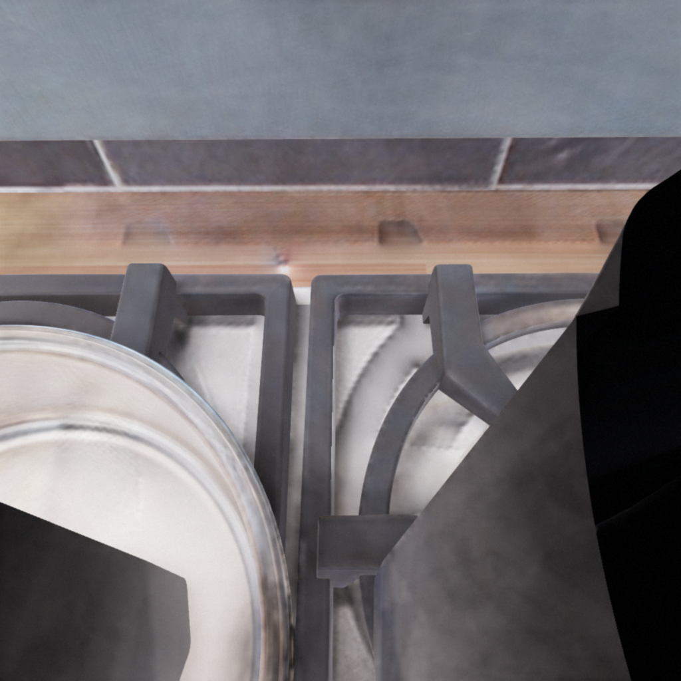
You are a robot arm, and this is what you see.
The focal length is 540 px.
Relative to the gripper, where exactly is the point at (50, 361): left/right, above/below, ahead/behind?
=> left: 4.1 centimetres, up: 3.2 centimetres, forward: 2.1 centimetres
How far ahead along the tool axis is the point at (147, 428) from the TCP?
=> roughly 3.4 centimetres
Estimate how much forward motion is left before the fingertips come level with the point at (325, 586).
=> roughly 2.4 centimetres
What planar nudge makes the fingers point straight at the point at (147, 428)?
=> left: 3.0 centimetres, up: 1.4 centimetres
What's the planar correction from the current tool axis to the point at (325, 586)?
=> right: 0.6 centimetres, down: 1.4 centimetres
